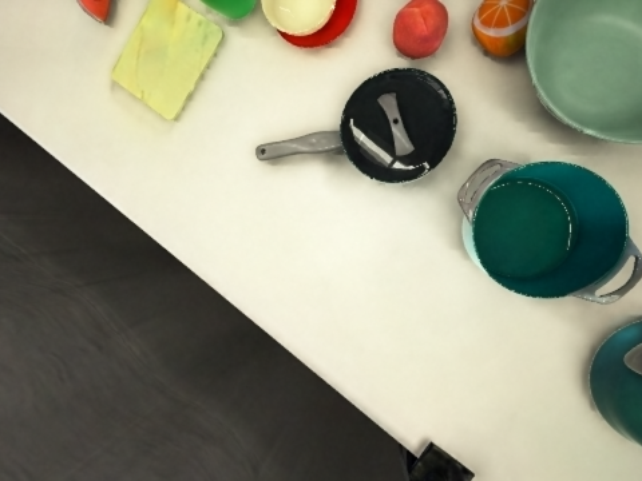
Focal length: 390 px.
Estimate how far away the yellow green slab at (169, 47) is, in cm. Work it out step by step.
Physical span: about 12.4 cm
Edges: (139, 98), (193, 9)
Apparent span = sqrt((193 - 139)^2 + (98 - 9)^2) = 104 px
Depth = focal length * physical span / apparent span = 390 * 12.4 / 104 = 46.5 cm
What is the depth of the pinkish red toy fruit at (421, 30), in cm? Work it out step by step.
Physical span: about 4.9 cm
Edges: (393, 30), (446, 30)
Apparent span = 446 - 393 = 53 px
Depth = focal length * physical span / apparent span = 390 * 4.9 / 53 = 36.1 cm
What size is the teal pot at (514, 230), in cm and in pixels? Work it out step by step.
Physical span: about 11.4 cm
Edges: (545, 297), (559, 161)
Apparent span = sqrt((559 - 545)^2 + (297 - 161)^2) = 137 px
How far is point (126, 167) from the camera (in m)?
0.504
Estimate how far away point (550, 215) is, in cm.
38.3
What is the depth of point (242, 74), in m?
0.458
